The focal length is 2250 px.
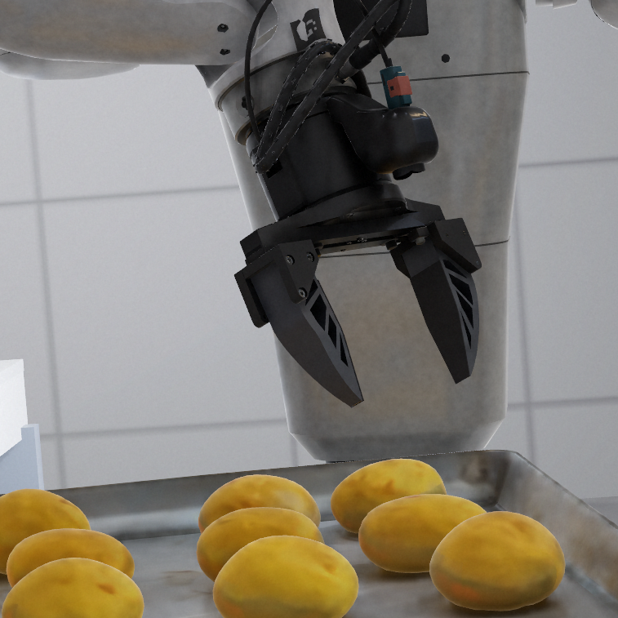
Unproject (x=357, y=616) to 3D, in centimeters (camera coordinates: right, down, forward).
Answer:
(2.5, 15.8, 115.6)

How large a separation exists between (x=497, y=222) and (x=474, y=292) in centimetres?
22.6

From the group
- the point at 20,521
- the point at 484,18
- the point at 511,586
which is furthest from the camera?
the point at 484,18

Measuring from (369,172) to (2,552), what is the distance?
315 millimetres

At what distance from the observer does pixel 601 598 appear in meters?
1.15

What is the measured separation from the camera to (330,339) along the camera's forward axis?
1191 millimetres

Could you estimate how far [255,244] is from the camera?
47.14 inches

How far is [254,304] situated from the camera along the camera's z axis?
1.20 meters

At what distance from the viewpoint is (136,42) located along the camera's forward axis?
1.26 meters

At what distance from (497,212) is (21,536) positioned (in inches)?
15.69

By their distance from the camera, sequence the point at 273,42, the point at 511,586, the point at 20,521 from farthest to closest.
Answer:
the point at 20,521 > the point at 273,42 > the point at 511,586

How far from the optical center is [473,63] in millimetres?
1468

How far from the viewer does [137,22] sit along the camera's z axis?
1253mm

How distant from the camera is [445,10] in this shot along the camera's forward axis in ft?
4.81

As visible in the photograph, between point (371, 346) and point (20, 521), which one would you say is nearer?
point (20, 521)

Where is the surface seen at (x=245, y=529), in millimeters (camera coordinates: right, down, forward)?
(-35, 121, 1237)

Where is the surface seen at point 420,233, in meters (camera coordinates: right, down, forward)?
(0.063, -0.043, 1.273)

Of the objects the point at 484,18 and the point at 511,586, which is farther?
the point at 484,18

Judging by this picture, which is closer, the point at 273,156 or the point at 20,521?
the point at 273,156

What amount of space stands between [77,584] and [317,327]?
0.19 meters

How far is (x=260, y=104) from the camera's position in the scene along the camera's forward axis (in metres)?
1.24

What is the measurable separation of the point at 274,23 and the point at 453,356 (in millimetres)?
214

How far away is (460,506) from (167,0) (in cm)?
32.5
